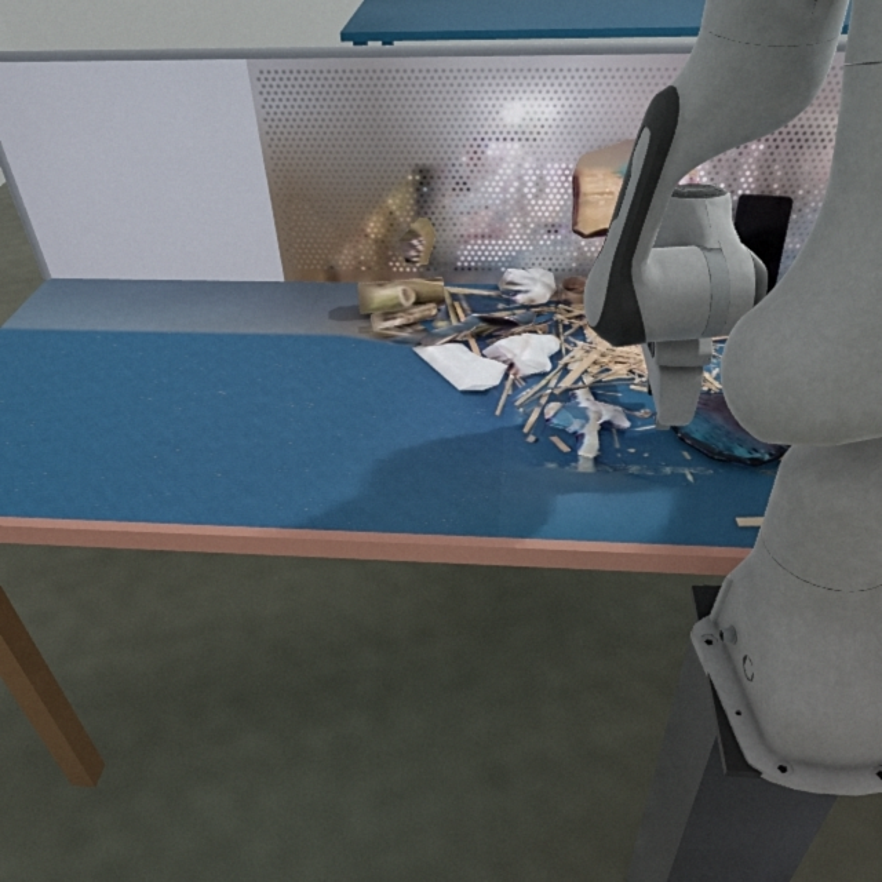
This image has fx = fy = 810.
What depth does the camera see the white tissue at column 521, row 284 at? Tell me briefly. Close to 1.31 metres.
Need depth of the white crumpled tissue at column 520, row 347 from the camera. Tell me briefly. About 1.17 metres from the camera.
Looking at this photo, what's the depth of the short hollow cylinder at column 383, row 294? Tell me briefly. 1.27 metres.
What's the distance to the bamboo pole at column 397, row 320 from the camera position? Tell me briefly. Approximately 1.26 metres.
